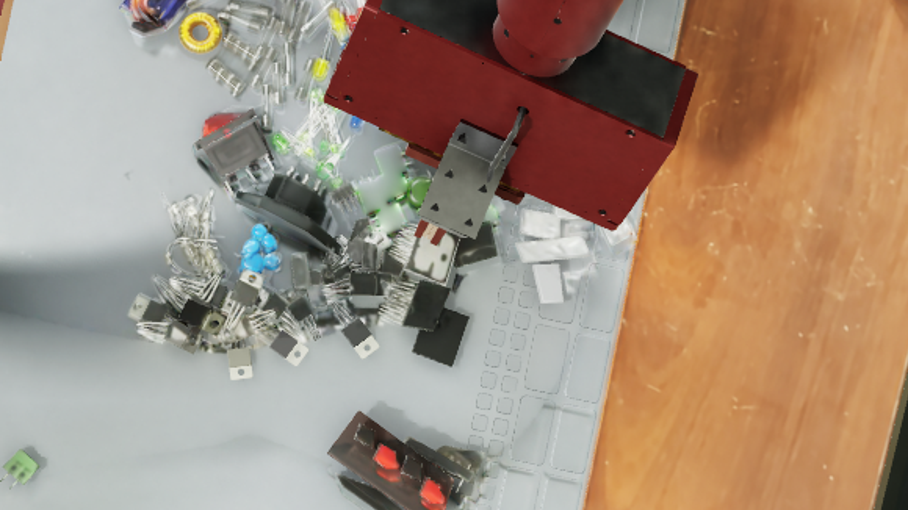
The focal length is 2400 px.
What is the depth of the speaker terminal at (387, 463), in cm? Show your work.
Actual size: about 5.9 cm
Edge pixels: (342, 431), (445, 505)
Size in the image = sqrt((445 - 342)^2 + (505 - 431)^2) = 127 px
Distance = focal length * actual size / size in the image = 2400 * 5.9 / 127 = 111.5 cm
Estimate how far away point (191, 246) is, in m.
1.131
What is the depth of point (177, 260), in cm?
113.4
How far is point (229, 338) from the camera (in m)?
1.131
